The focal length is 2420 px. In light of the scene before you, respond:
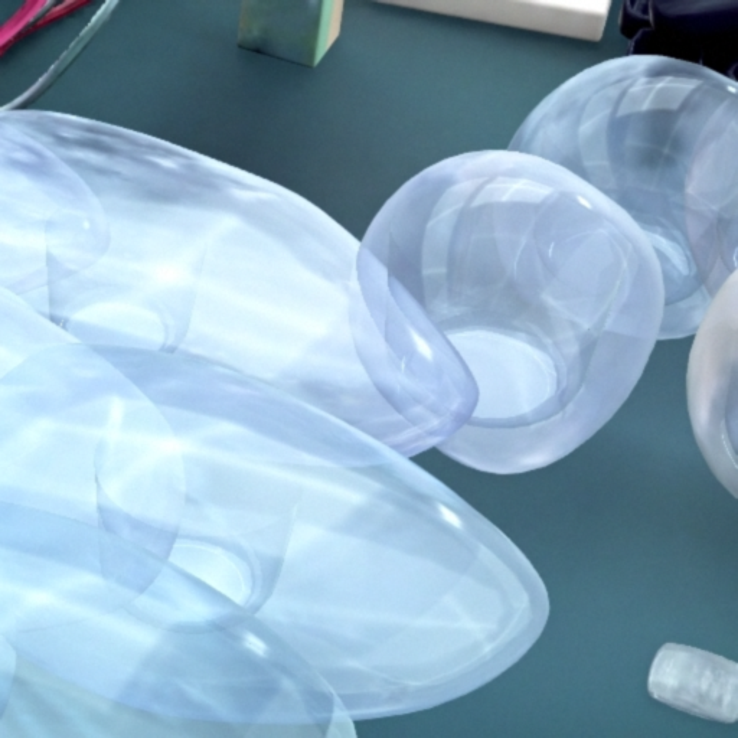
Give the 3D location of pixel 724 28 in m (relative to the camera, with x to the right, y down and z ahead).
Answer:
(0.146, -0.140, 0.991)

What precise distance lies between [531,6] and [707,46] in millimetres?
75

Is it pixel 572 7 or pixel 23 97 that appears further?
pixel 572 7

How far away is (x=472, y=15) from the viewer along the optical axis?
102.0cm

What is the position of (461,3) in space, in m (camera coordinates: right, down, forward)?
(0.039, -0.154, 1.017)

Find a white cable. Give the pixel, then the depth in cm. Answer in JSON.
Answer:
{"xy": [107, 6], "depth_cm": 83.1}

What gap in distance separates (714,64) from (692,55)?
1.1 cm

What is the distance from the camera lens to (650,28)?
1010mm

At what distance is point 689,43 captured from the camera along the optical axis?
1008mm

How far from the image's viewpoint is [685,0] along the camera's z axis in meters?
1.00

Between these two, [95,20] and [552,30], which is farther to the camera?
[552,30]

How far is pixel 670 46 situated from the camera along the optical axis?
101.2 cm

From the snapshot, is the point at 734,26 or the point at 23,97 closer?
the point at 23,97

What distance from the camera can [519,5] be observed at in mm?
1014

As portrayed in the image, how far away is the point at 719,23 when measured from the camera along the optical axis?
0.99 metres

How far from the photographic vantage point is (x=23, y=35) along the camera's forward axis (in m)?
0.96

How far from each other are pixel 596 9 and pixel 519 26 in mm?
33

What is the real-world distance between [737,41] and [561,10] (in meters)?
0.07
